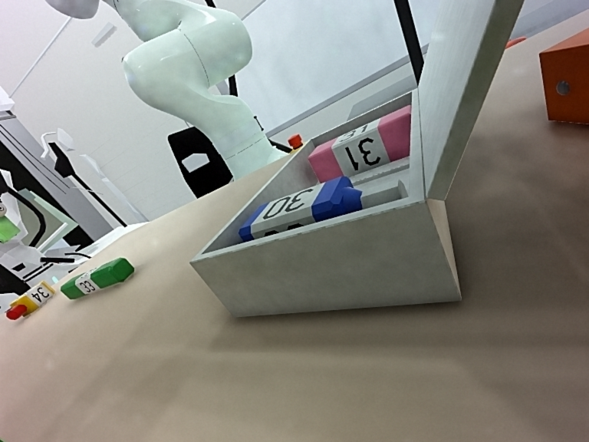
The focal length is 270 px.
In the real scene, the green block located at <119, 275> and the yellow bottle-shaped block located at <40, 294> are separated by 189 mm, point to point.
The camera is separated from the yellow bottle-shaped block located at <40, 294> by 303 mm.
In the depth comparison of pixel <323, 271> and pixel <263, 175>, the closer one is pixel <323, 271>.
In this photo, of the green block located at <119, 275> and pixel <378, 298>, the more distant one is the green block located at <119, 275>.
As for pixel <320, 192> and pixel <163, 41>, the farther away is pixel <163, 41>.
